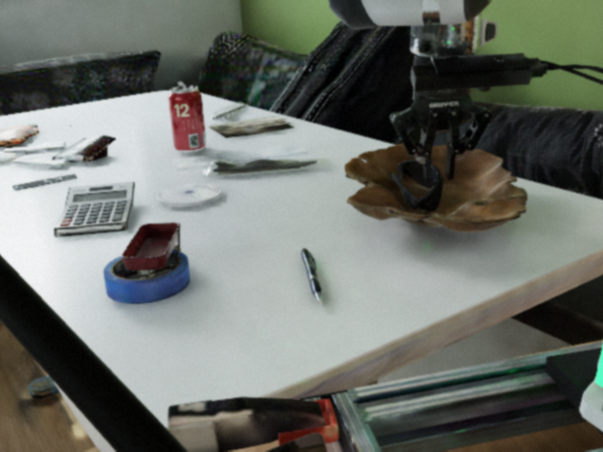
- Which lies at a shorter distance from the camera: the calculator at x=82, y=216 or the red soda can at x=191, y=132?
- The calculator
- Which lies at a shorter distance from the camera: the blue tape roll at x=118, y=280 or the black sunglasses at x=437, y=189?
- The blue tape roll
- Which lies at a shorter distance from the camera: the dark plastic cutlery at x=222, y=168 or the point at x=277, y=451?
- The point at x=277, y=451
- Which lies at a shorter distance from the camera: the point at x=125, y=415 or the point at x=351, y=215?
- The point at x=125, y=415
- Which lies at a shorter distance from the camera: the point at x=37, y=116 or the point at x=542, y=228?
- The point at x=542, y=228
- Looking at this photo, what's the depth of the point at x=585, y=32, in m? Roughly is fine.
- 1.52 meters
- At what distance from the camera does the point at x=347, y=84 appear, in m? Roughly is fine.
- 1.71 meters
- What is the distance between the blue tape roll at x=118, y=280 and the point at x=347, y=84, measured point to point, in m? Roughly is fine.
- 1.12 meters
